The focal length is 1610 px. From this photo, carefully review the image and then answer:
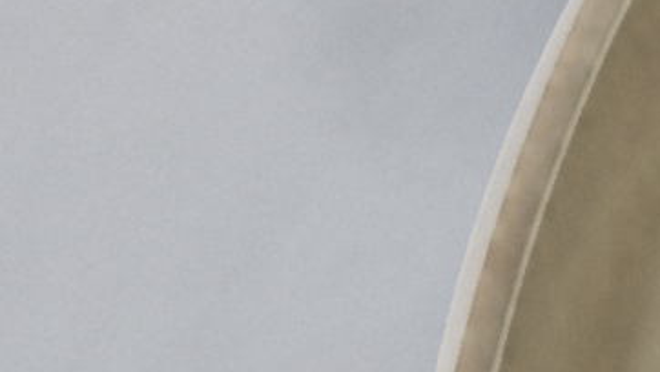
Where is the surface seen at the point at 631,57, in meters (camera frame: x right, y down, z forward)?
(0.024, -0.010, 0.129)

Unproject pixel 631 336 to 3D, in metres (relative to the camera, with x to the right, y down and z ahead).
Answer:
(0.026, 0.013, 0.138)

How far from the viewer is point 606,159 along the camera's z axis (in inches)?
5.18

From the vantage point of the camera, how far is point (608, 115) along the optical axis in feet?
0.426

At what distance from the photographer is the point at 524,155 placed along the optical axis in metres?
0.090

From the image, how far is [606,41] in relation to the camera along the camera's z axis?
91 millimetres

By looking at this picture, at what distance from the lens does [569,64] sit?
0.090 m

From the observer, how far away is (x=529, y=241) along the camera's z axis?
0.090 m

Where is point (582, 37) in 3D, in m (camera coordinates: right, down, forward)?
(0.014, -0.008, 0.090)

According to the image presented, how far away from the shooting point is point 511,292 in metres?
0.090

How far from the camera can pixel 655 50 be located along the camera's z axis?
0.431 ft

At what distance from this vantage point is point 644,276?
137 millimetres
